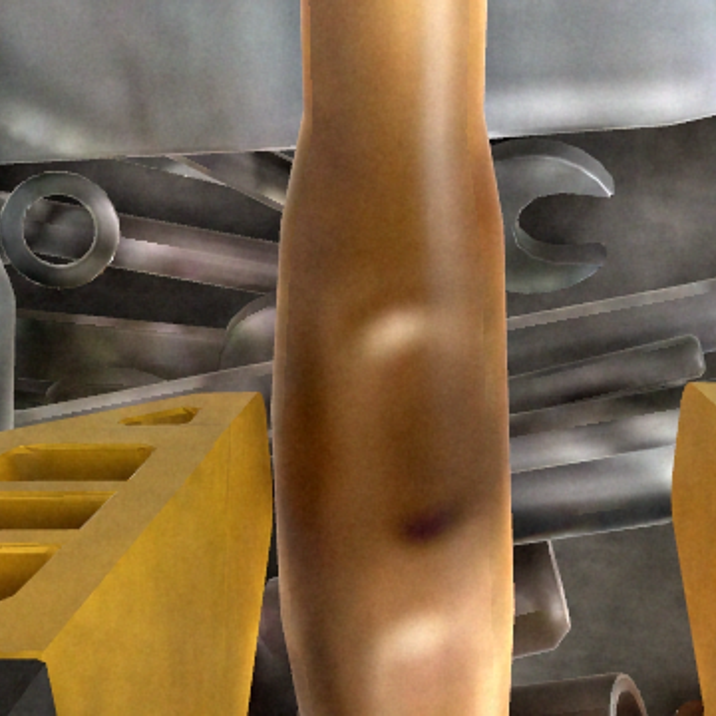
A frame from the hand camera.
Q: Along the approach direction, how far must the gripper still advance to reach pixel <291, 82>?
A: ~2.7cm
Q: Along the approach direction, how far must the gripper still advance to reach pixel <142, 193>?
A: ~5.0cm
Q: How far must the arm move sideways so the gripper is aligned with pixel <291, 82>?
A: left: 1.8cm
